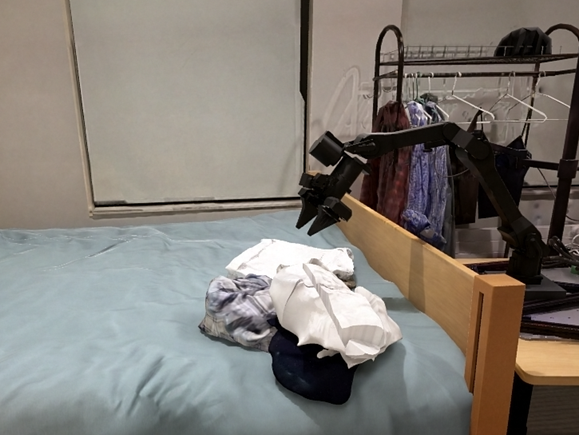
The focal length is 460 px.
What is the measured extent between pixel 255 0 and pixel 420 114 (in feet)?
3.581

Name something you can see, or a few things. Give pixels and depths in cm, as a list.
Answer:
- white cloth [294,298]: 92.1 cm

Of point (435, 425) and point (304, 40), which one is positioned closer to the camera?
point (435, 425)

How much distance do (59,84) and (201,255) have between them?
1.392m

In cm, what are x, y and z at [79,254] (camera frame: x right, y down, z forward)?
(-79.7, 14.0, 169.6)

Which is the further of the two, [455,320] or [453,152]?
[453,152]

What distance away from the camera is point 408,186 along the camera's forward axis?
240.5 centimetres

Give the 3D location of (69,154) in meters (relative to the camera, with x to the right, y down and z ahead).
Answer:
(-1.195, -0.339, 2.454)

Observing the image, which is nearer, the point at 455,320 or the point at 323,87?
the point at 455,320

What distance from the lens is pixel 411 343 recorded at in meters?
1.023

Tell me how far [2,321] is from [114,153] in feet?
5.353

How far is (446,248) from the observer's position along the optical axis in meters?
2.501

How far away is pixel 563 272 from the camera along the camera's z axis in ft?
4.757

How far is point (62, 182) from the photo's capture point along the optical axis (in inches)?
97.55

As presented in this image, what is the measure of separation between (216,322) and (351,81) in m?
1.948

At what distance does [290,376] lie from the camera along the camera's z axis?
0.898m

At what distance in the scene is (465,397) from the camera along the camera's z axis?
0.934 metres

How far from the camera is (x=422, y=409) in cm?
92.7
